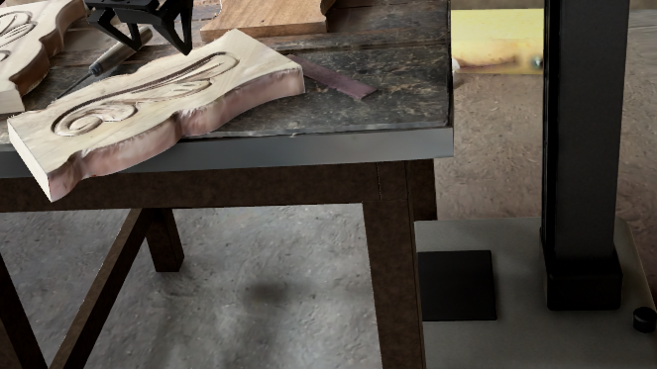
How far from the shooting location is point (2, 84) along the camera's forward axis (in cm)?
114.7

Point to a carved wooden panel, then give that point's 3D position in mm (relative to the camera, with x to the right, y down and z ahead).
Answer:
(133, 130), at (-228, -64, 1001)

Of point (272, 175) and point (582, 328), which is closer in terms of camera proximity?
point (272, 175)

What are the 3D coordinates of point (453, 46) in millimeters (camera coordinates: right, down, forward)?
(402, -448, 2792)

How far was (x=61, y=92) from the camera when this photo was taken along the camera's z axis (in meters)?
1.189

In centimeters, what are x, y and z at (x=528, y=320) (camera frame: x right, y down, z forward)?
(36.1, 24.5, 157.6)

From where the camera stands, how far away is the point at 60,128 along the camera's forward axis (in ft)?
3.391

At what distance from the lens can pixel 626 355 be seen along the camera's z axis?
148.0 cm

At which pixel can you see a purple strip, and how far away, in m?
[330, 75], 1.120 m

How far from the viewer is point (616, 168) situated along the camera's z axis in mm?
1436

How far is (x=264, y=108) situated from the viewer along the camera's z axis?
1.078m

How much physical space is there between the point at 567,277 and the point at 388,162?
2.004 ft

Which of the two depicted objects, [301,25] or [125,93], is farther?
[301,25]

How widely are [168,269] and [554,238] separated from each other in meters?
0.989

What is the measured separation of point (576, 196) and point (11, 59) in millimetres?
929

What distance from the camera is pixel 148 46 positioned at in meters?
1.277

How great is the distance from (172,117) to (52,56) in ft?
1.230

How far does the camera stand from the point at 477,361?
150.8 centimetres

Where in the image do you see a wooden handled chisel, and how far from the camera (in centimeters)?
[104, 60], 120.3 centimeters

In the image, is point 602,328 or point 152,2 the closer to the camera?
point 152,2
